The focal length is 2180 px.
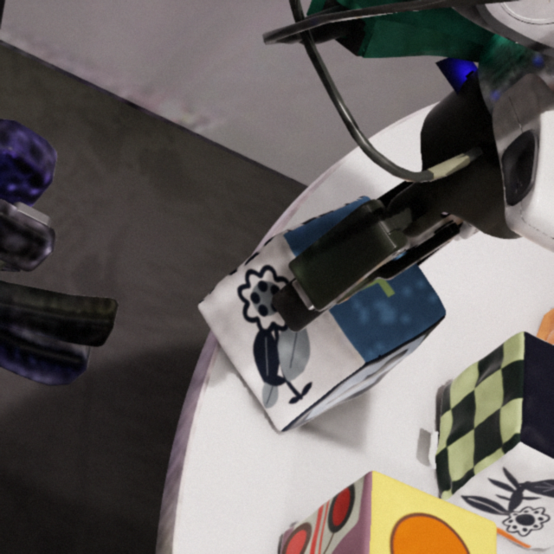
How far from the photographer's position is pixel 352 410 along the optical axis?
115.3cm

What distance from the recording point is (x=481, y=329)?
4.079 feet

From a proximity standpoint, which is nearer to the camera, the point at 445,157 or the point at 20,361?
the point at 445,157

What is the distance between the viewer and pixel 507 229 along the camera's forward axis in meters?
1.001

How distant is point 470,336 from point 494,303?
36mm

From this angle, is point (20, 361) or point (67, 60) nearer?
point (20, 361)

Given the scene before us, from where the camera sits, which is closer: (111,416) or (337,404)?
(337,404)

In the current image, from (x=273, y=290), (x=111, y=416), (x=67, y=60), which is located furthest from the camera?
(x=67, y=60)

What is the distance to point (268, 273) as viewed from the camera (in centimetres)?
108.0

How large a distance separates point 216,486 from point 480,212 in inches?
7.82

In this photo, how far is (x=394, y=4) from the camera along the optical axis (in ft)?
2.734

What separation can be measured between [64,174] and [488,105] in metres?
1.221

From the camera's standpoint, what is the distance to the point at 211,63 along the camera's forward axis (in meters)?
2.177

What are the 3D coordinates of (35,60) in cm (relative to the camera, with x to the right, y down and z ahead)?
(-24.3, -21.8, 218.9)

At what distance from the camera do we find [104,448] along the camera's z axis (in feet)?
6.584

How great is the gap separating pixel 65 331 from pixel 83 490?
3.001 feet

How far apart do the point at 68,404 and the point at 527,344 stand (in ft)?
3.064

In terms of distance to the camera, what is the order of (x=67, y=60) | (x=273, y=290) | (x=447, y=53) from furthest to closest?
1. (x=67, y=60)
2. (x=273, y=290)
3. (x=447, y=53)

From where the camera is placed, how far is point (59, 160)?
2145mm

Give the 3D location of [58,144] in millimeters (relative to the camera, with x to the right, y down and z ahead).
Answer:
(-216, -130, 2154)

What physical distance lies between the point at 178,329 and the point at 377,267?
3.751 feet

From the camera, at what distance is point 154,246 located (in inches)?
85.26

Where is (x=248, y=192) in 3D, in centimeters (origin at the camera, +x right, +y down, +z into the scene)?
(-2.9, -8.8, 228.2)
